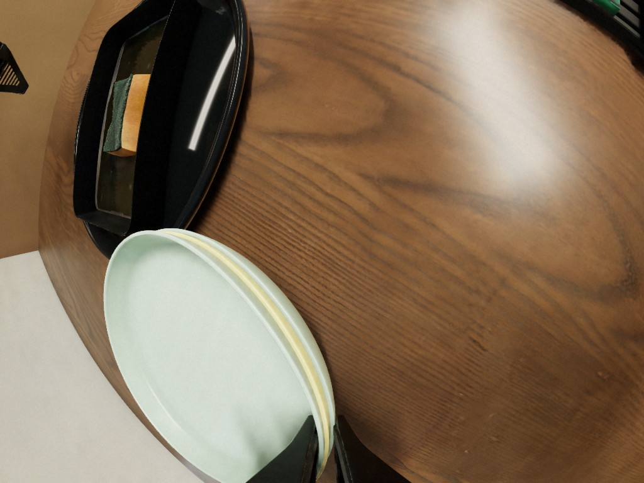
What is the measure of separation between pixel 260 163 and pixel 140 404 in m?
0.223

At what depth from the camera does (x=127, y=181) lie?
25.8 centimetres

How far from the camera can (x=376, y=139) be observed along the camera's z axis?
168 millimetres

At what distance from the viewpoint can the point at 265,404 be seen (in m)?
0.132

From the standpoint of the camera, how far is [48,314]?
0.417 meters

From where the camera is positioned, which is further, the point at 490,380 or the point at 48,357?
the point at 48,357

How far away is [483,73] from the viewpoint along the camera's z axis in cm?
13.6

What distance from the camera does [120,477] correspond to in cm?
24.7

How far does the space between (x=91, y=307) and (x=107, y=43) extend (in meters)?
0.428

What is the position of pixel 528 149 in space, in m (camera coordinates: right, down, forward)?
(0.127, -0.057, 0.133)

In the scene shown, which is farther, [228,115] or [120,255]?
[228,115]

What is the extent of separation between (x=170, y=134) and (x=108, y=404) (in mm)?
501

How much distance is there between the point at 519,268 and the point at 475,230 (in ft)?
0.127

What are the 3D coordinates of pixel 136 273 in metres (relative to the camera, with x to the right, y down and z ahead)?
(-0.128, 0.022, 0.163)

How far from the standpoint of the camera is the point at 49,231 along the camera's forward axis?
1.483 ft

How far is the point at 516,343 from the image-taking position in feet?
0.482

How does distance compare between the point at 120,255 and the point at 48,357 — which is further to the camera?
the point at 48,357
